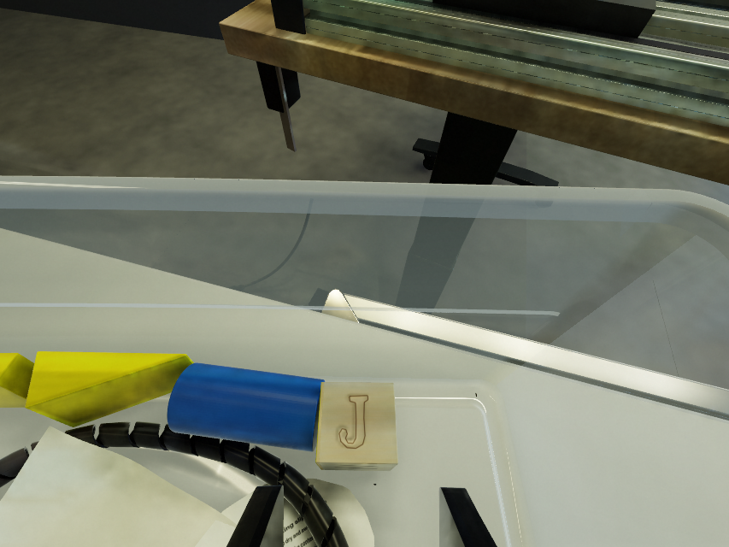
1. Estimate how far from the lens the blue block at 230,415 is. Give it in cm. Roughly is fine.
about 13 cm
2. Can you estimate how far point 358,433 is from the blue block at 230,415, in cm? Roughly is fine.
about 5 cm
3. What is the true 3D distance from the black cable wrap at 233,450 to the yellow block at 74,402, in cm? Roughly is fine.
about 7 cm
